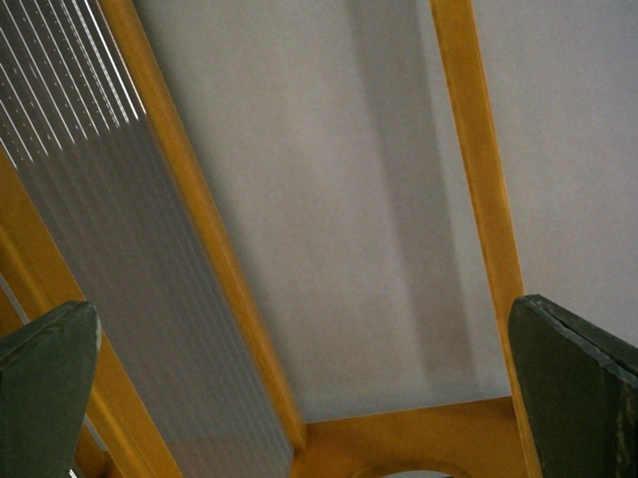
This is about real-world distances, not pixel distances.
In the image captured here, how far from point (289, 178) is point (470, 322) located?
0.439ft

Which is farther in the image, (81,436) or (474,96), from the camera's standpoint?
(81,436)

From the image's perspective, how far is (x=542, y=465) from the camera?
5.24 inches

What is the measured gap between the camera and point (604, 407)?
10.3cm

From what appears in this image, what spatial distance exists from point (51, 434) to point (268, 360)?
0.834ft

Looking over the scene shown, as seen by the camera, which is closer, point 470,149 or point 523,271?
point 470,149

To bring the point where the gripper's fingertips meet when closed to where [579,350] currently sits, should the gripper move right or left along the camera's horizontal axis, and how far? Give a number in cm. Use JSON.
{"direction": "right", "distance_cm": 4.4}

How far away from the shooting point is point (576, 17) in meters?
0.299

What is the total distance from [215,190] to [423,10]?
0.138 meters

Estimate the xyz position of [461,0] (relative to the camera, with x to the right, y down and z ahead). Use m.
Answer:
(0.039, -0.065, 0.190)

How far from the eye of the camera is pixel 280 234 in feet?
1.234

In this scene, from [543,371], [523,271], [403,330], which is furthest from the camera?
[403,330]

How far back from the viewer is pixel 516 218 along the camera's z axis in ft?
1.170

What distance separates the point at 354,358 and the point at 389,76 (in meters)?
0.177

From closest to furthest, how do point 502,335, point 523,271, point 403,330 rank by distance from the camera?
point 502,335 < point 523,271 < point 403,330

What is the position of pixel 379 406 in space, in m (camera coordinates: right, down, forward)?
(0.038, 0.106, 0.441)

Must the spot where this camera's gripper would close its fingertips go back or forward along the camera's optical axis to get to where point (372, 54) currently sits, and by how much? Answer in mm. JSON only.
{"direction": "forward", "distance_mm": 173}

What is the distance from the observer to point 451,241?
36.8cm

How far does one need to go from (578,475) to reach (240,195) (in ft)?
0.889

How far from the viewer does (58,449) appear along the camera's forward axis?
0.421 feet

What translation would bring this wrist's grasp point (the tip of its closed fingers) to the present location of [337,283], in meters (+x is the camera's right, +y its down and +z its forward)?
(0.013, 0.015, 0.247)

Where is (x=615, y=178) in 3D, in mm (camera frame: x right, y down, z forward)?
(144, -29, 339)

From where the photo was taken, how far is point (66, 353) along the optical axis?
131 mm

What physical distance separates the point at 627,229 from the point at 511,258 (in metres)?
0.156

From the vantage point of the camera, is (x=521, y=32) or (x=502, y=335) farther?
(x=521, y=32)

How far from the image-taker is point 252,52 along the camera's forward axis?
1.057 feet

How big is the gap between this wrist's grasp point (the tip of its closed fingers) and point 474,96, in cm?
9.2
